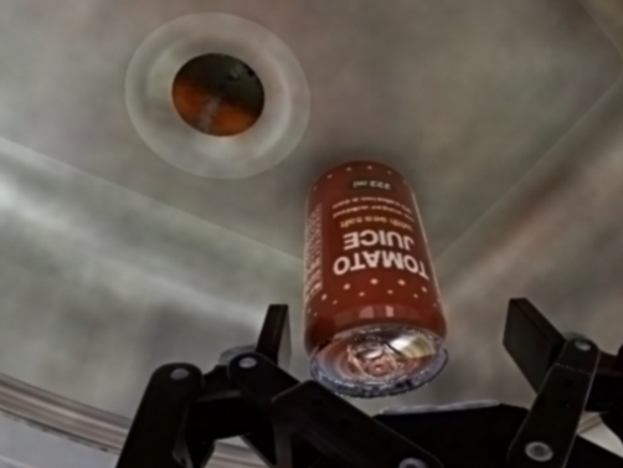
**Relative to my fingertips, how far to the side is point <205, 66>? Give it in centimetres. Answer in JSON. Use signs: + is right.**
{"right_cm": -8.4}

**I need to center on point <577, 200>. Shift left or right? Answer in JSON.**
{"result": "right"}

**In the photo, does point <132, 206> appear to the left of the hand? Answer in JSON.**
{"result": true}

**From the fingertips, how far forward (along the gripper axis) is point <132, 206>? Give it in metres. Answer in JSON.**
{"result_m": 0.069}

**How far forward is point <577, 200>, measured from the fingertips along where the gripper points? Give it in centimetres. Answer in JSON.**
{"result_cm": 5.7}

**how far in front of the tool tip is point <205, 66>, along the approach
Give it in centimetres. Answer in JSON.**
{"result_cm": 4.6}

